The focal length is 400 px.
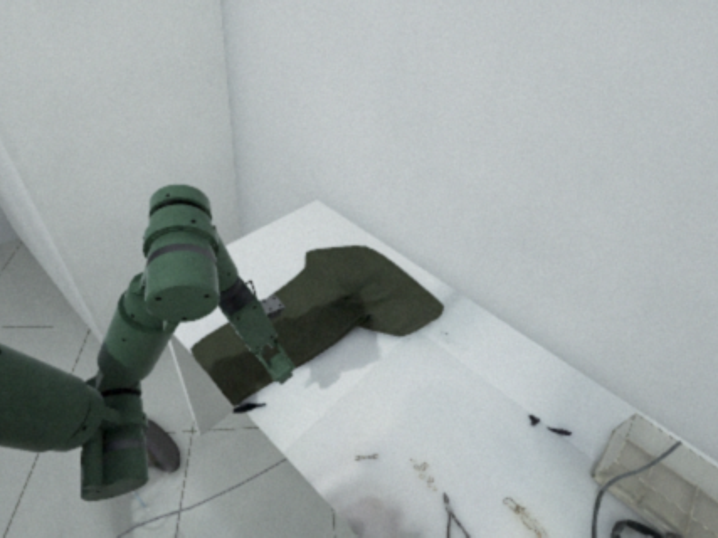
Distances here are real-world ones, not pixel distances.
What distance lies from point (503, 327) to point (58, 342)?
156.8cm

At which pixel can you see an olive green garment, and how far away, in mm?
[335, 295], 846 mm

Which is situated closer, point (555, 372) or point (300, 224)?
point (555, 372)

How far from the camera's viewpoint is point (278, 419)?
0.657 m

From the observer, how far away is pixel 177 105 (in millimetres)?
1072

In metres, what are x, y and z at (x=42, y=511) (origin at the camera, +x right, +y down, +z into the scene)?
(-0.893, 0.685, 1.096)

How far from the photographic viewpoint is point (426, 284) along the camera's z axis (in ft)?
3.063

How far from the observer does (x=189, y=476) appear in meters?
1.217

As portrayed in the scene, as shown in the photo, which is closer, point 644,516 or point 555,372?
point 644,516

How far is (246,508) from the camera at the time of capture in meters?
1.181

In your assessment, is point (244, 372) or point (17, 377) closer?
point (17, 377)

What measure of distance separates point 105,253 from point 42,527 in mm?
773

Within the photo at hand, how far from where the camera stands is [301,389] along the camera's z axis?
2.303 ft

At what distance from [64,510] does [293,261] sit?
997mm

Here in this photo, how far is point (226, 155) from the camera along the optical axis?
1290mm

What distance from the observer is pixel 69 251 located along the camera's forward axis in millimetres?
1059

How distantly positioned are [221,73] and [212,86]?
0.044 metres

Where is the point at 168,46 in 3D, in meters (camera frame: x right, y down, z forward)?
(-0.472, -0.551, 0.975)
